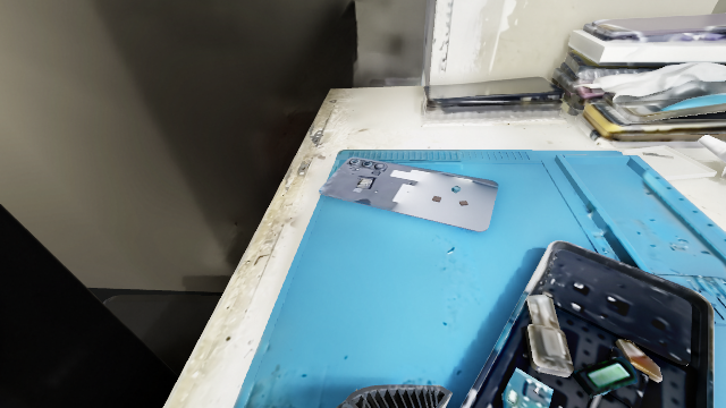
The grey phone back cover near x=353, y=181 appears at a camera distance of 293 millimetres.
For the spot at pixel x=136, y=340 versus the spot at pixel x=365, y=224, the deeper object is the spot at pixel x=136, y=340.
The range from the camera to the spot at pixel x=650, y=387 is 135 millimetres.
The distance from the camera to the spot at pixel x=429, y=336 comes out to 172 millimetres.
The spot at pixel x=106, y=383 lies at roughly 464 millimetres from the camera.
